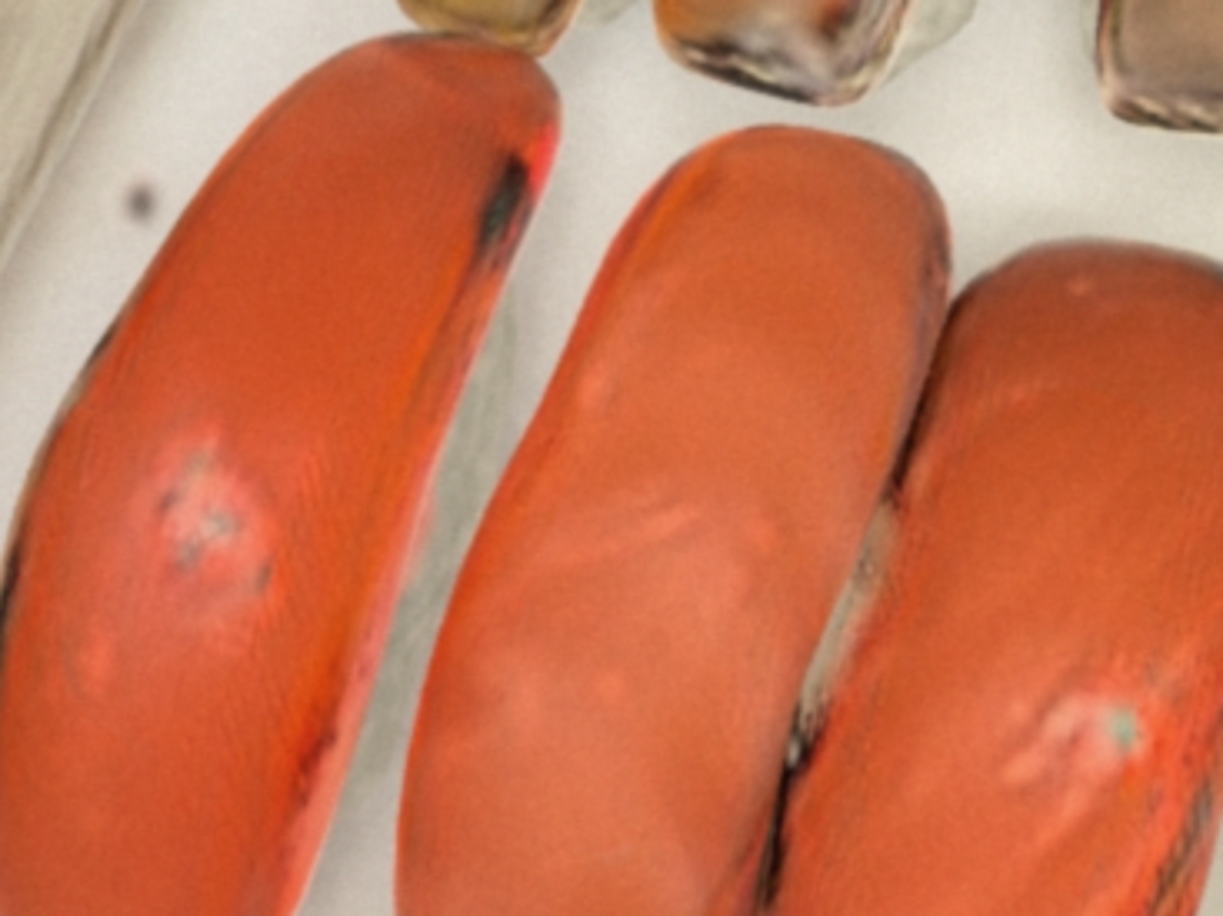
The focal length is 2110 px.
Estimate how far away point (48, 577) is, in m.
0.127
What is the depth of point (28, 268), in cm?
16.7
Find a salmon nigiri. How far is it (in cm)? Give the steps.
Pixel: (274, 631)
Edge pixels: (43, 438), (446, 589)
Size in pixels = √((446 − 43)² + (589 − 438)²) = 430 px
True size ≈ 2.7 cm
Distance = focal length × true size ÷ size in pixels = 2110 × 2.7 ÷ 430 = 13.2 cm
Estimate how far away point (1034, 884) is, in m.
0.115
